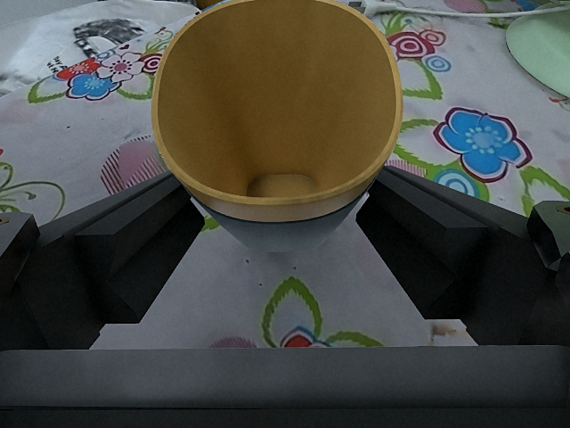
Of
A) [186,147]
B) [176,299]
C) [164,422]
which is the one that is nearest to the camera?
[164,422]

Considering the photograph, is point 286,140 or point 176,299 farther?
point 176,299

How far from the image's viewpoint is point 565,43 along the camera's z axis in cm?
27.4

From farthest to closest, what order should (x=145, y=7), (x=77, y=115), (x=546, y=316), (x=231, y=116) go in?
1. (x=145, y=7)
2. (x=77, y=115)
3. (x=231, y=116)
4. (x=546, y=316)

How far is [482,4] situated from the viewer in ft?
1.146

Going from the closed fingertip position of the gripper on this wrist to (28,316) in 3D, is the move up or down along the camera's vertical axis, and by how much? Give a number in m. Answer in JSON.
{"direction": "down", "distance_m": 0.025}

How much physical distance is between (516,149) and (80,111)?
0.385 metres

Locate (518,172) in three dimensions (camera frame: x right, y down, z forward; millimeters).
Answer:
(195, -35, 222)

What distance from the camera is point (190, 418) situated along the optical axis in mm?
17

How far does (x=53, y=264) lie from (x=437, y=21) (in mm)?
436

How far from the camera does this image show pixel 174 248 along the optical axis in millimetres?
76

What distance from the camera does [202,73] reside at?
0.081 m

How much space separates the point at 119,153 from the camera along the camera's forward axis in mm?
201

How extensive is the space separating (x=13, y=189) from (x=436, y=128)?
34.7cm

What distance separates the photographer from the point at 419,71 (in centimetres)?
27.6

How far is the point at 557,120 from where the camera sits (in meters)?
0.255

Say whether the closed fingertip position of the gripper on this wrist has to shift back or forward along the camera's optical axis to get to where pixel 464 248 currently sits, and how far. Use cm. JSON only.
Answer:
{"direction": "back", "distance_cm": 5.8}

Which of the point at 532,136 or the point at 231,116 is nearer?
the point at 231,116

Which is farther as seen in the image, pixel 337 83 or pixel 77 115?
pixel 77 115

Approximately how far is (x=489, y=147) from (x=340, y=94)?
0.212 metres

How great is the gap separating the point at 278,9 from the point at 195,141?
0.151 ft

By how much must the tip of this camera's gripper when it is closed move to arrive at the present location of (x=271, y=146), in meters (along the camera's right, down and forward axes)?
(-0.005, -0.028, 0.032)

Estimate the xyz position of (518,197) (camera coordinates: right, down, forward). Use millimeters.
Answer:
(184, -13, 211)

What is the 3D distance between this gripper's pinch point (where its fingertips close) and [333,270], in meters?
0.087

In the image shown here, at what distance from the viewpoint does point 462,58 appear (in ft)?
0.956

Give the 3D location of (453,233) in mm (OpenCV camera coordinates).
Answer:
(31, 3, 48)

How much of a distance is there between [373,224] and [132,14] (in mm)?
659
